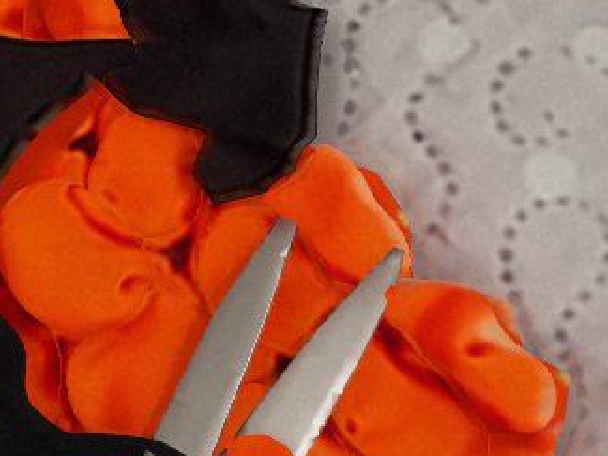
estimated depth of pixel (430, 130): 0.208m
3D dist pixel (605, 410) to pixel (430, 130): 0.058m
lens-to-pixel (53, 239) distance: 0.199m
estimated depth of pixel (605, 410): 0.199m
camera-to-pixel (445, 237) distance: 0.204m
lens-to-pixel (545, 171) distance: 0.207m
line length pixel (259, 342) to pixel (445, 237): 0.039m
